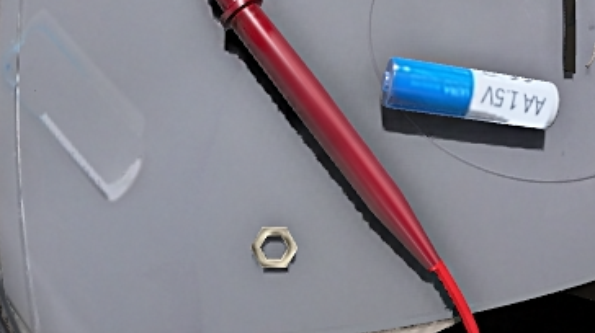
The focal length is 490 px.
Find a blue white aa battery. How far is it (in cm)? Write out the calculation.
Pixel: (422, 85)
Edge pixels: (466, 119), (473, 70)
Span in pixels = sqrt((473 - 466)**2 + (119 - 70)**2) = 49 px
Actual span ~ 1.3 cm
Distance = focal length * actual span / span in pixels = 490 * 1.3 / 49 = 13.0 cm
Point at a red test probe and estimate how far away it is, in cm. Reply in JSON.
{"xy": [273, 61], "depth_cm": 12.6}
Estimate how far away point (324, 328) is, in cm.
12.3
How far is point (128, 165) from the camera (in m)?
0.132
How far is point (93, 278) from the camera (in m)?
0.126
